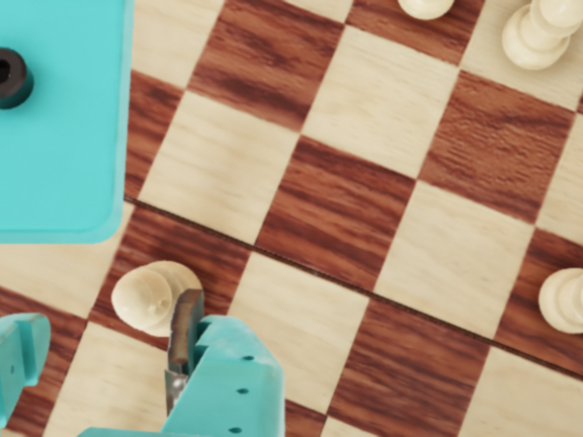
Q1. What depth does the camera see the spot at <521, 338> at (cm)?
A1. 19.5 cm

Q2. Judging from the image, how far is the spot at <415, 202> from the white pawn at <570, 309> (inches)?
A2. 1.7 in

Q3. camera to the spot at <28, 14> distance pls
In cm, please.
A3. 5.6 cm

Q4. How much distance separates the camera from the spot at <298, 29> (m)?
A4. 0.205 m

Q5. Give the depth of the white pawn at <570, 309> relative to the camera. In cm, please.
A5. 18.5 cm

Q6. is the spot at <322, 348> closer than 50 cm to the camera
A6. yes

